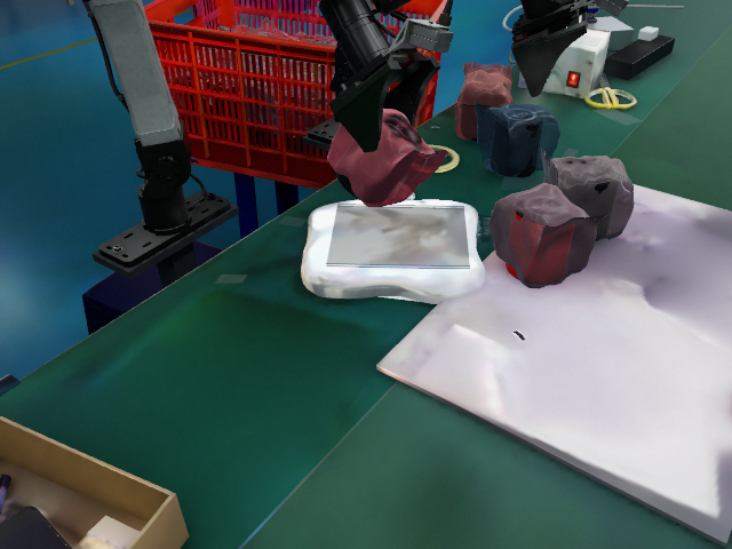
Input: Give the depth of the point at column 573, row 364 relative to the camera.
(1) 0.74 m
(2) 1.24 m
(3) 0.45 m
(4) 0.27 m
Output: (1) 0.74 m
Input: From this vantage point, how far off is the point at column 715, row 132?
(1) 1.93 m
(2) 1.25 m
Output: (2) 1.25 m
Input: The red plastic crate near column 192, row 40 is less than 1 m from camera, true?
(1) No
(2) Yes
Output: (1) No
